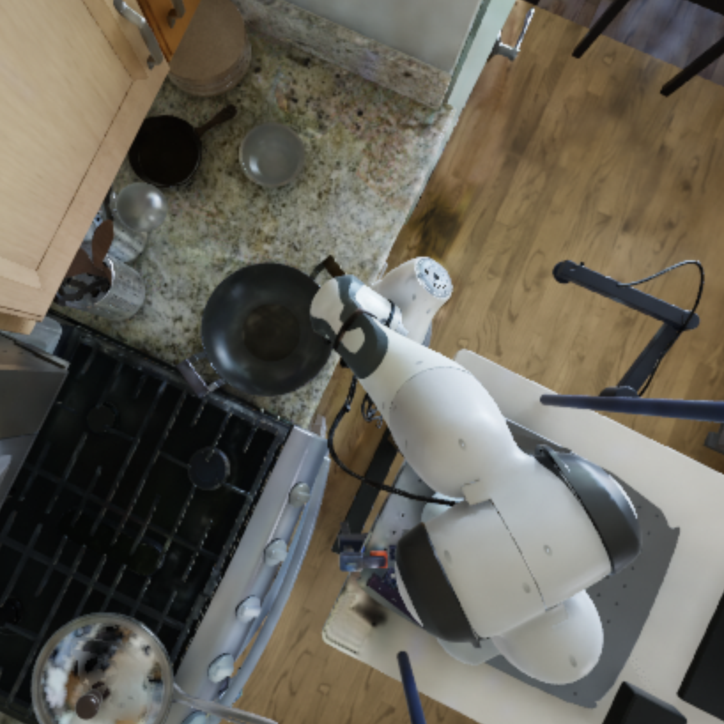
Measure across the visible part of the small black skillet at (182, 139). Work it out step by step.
Physical size ≈ 12.8 cm
Opposite edges: (151, 117), (201, 152)
Apparent size = √((201 - 151)² + (152 - 117)²) = 61 px
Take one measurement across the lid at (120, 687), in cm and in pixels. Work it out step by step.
Physical size ≈ 26.6 cm
Opposite edges: (33, 687), (173, 687)
Apparent size = 173 - 33 = 140 px
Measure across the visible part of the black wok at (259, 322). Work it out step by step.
Physical size ≈ 26.8 cm
Opposite edges: (258, 264), (262, 396)
Apparent size = √((262 - 258)² + (396 - 264)²) = 132 px
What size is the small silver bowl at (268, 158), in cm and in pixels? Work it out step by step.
Physical size ≈ 13.6 cm
Opposite edges: (238, 154), (304, 154)
Apparent size = 304 - 238 = 66 px
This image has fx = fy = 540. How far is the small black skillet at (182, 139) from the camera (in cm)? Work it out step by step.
Depth = focal length × physical size / apparent size = 540 × 12.8 / 61 = 113.3 cm
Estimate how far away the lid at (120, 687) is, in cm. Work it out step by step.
Depth = focal length × physical size / apparent size = 540 × 26.6 / 140 = 102.6 cm
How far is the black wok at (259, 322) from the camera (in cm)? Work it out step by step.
Depth = focal length × physical size / apparent size = 540 × 26.8 / 132 = 109.6 cm
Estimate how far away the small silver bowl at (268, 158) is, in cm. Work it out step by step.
Depth = focal length × physical size / apparent size = 540 × 13.6 / 66 = 111.3 cm
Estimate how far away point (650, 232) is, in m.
2.086
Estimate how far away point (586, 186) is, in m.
2.103
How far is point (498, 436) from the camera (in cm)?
48.6
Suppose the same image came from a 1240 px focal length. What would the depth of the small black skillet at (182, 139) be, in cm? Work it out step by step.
Depth = focal length × physical size / apparent size = 1240 × 12.8 / 61 = 260.2 cm
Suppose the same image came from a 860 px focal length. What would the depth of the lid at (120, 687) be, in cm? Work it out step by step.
Depth = focal length × physical size / apparent size = 860 × 26.6 / 140 = 163.4 cm
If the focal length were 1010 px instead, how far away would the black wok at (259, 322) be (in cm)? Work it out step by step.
Depth = focal length × physical size / apparent size = 1010 × 26.8 / 132 = 205.1 cm
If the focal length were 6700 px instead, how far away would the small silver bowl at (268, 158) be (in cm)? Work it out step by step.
Depth = focal length × physical size / apparent size = 6700 × 13.6 / 66 = 1380.6 cm
